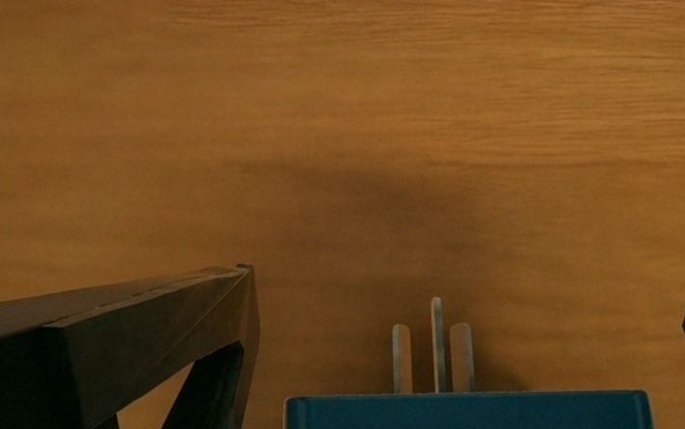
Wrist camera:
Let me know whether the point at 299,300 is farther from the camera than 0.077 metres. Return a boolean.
true
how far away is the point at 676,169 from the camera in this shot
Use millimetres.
around 163 millimetres
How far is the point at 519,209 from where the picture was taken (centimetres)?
around 16.2 centimetres
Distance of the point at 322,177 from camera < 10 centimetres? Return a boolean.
false
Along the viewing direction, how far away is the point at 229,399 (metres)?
around 0.088 metres
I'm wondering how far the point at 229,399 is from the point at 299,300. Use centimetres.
around 6.9 centimetres
